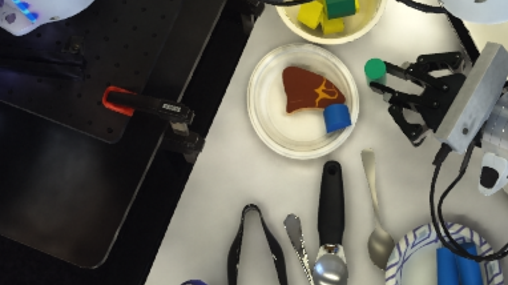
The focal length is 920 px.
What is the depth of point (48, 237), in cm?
104.8
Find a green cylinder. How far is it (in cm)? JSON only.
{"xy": [374, 64], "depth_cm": 119.8}
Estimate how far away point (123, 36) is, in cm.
109.8
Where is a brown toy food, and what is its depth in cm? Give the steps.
Position in the image: (307, 89)
Edges: (284, 91), (335, 85)
Size in pixels = sqrt((335 - 284)^2 + (91 - 85)^2) = 51 px
True size: about 6.9 cm
Depth = focal length * true size / size in pixels = 920 * 6.9 / 51 = 124.5 cm
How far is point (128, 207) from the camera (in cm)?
106.4
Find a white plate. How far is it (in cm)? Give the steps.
Position in the image: (298, 140)
Edges: (276, 49), (328, 152)
Size in pixels = sqrt((328 - 276)^2 + (152 - 49)^2) = 115 px
True size: about 16.3 cm
Depth = focal length * true size / size in pixels = 920 * 16.3 / 115 = 130.4 cm
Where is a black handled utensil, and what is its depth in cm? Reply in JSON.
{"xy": [325, 281], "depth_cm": 119.0}
